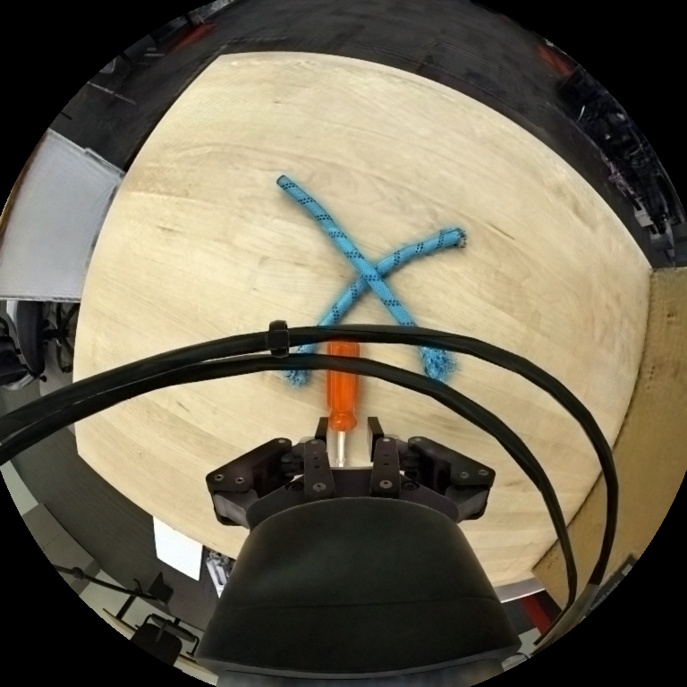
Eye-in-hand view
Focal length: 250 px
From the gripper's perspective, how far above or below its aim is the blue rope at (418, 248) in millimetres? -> Up by 157 mm
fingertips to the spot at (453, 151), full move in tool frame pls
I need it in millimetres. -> Right by 133 mm, up by 303 mm and forward by 64 mm
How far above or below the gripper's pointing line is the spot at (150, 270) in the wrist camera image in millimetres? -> Up by 152 mm
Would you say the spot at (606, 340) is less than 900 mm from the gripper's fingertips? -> Yep
